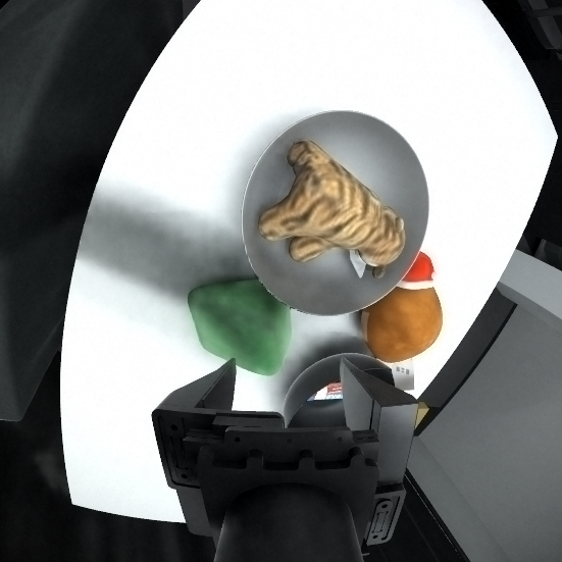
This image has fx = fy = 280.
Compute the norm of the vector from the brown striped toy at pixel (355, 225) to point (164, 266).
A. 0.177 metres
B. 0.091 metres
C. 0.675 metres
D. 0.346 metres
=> A. 0.177 metres
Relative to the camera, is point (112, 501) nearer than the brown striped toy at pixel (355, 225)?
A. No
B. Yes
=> A. No
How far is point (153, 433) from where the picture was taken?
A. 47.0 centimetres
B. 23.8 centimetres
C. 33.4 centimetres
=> C. 33.4 centimetres
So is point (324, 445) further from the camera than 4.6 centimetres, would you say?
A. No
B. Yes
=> B. Yes
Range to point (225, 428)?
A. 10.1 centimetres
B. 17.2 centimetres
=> A. 10.1 centimetres
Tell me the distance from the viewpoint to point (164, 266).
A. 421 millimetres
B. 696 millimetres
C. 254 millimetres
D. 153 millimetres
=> C. 254 millimetres
